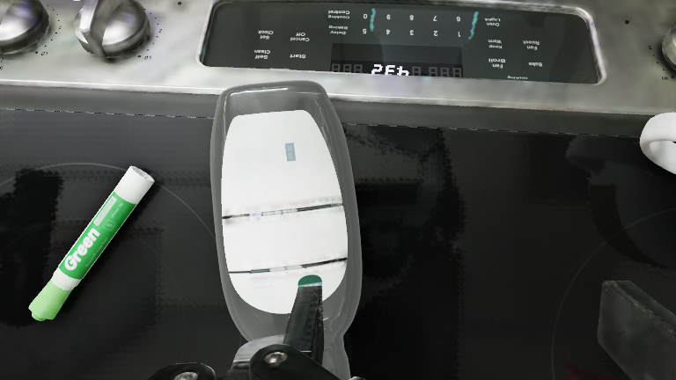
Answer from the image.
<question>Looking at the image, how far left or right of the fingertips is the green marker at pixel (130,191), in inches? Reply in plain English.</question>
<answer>With respect to the gripper tips, the lateral displacement of the green marker at pixel (130,191) is 7.1 inches to the left.</answer>
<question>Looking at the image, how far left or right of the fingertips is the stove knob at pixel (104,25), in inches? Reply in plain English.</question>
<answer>With respect to the gripper tips, the lateral displacement of the stove knob at pixel (104,25) is 8.1 inches to the left.</answer>
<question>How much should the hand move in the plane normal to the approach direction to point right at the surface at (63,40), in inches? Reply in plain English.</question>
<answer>To center the surface at (63,40) on the tool axis, the gripper moves 9.7 inches to the left and 3.7 inches up.</answer>
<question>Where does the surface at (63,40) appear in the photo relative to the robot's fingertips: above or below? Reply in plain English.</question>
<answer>The surface at (63,40) appears above the robot's fingertips in the photo.</answer>
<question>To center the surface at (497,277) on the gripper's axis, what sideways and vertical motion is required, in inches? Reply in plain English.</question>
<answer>The alignment correction needed for the surface at (497,277) in the end effector's frame is 2.6 inches to the right and 2.5 inches down.</answer>
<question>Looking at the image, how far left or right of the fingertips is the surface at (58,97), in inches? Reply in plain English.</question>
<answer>With respect to the gripper tips, the lateral displacement of the surface at (58,97) is 9.5 inches to the left.</answer>
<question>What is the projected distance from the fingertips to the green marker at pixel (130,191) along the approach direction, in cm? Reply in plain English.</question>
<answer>Looking down the gripper's axis, the fingertips are behind the green marker at pixel (130,191) by 15.9 centimetres.</answer>
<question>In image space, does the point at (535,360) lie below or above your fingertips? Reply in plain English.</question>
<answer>In the shot, the point at (535,360) is below the fingertips.</answer>
